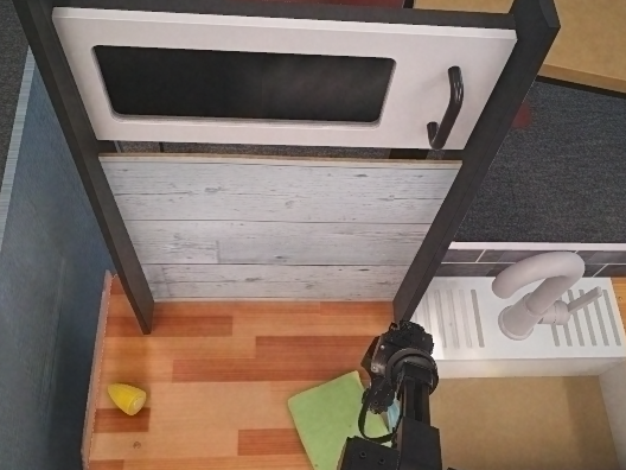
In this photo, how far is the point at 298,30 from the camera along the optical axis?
1.416 feet

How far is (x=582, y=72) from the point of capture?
0.839 metres

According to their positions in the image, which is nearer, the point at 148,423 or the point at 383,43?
the point at 383,43

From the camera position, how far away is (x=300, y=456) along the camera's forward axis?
76.8 cm

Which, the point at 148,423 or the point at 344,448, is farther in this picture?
the point at 148,423

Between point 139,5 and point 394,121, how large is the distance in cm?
21.7

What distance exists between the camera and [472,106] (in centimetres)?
50.8

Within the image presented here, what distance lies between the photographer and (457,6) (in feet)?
2.869

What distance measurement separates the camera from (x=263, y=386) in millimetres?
803

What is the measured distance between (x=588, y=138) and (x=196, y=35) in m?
1.526

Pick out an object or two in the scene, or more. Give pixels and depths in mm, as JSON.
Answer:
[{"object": "tap spout", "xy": [560, 271], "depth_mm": 667}, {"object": "tap lever", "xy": [560, 319], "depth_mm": 822}, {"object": "microwave door", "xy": [231, 75], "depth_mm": 475}, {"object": "yellow cone", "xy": [126, 395], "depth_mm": 756}]

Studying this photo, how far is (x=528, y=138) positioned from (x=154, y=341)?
1.236 metres

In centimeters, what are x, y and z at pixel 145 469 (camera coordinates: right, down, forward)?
(-19.6, 27.4, 74.9)

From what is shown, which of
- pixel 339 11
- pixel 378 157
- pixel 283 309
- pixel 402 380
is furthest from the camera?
pixel 378 157

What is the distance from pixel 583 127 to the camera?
5.646 ft

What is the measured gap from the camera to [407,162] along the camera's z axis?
0.567m

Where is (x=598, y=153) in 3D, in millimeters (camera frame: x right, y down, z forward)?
(772, -220, 1683)

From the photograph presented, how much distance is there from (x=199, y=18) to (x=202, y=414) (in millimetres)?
513
